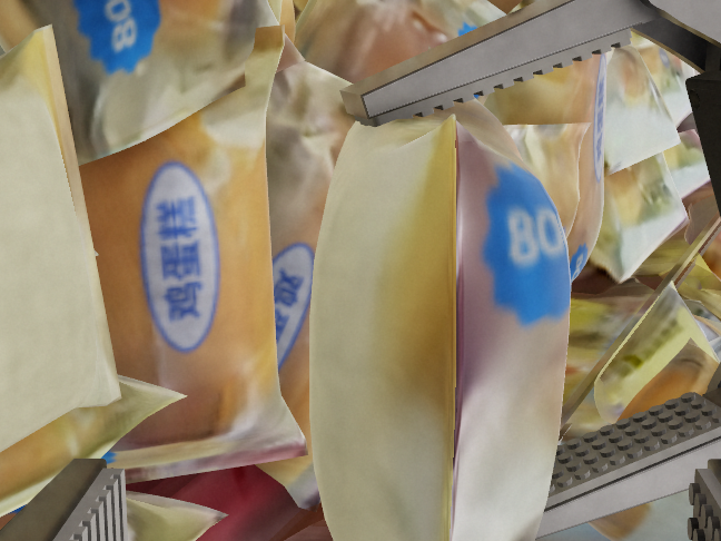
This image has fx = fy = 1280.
[INFO] 3D dist the surface at [464, 313] to the surface at [373, 423] (cm): 2.8
[INFO] est. distance the surface at [415, 409] to the surface at [424, 150] (cm): 4.1
[INFO] the surface at [415, 409]/the surface at [51, 474] farther from lens: surface at [51, 474]
[INFO] the surface at [11, 82] depth value (cm): 29.6
[INFO] camera-to-surface at [216, 154] distance (cm): 37.4
[INFO] camera range to the surface at [424, 150] (cm): 19.4
[INFO] straight-line distance the surface at [51, 474] to the surface at [11, 82] (cm): 10.5
[INFO] the surface at [464, 313] z distance from camera (cm): 19.3
